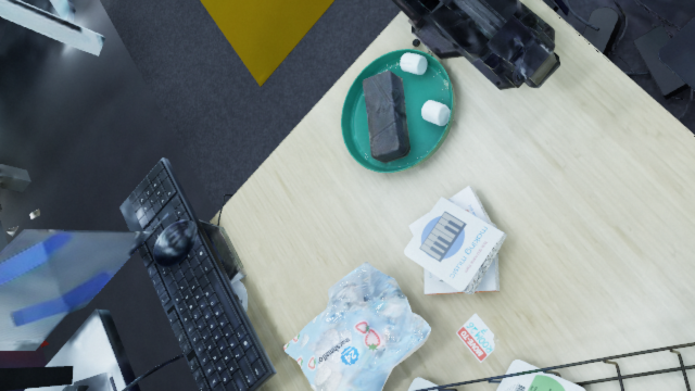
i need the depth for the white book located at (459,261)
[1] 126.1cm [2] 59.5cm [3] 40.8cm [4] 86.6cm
[4] 86.6cm
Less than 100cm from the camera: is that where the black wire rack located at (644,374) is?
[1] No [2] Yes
[2] Yes
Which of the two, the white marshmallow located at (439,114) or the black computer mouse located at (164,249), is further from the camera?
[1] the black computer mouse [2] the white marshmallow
[1] the black computer mouse
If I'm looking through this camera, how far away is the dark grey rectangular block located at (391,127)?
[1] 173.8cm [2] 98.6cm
[2] 98.6cm
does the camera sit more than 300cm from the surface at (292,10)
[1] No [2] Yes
[1] No
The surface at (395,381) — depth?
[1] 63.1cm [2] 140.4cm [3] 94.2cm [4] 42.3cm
[3] 94.2cm
